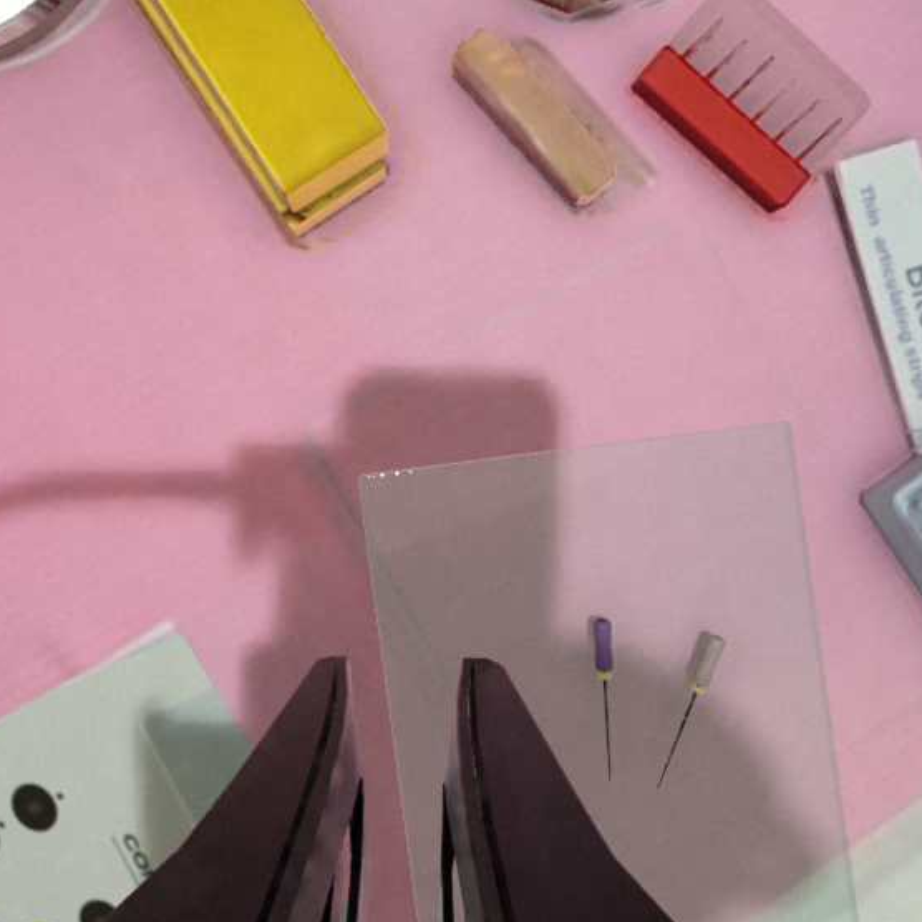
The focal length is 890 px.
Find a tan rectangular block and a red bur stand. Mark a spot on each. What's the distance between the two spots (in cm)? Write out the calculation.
Tan rectangular block: pixel (544, 130), depth ≈ 17.9 cm
Red bur stand: pixel (773, 72), depth ≈ 18.3 cm
Difference in the image plane ≈ 4.9 cm
Depth difference = 18.3 - 17.9 = 0.4 cm
Total distance = √(difference in the image plane² + depth difference²) = √(4.9² + 0.4²) = 4.9 cm
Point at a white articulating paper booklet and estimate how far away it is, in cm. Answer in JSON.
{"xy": [921, 337], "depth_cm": 18.9}
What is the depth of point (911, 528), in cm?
17.7
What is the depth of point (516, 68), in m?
0.179
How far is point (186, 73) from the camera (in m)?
0.175
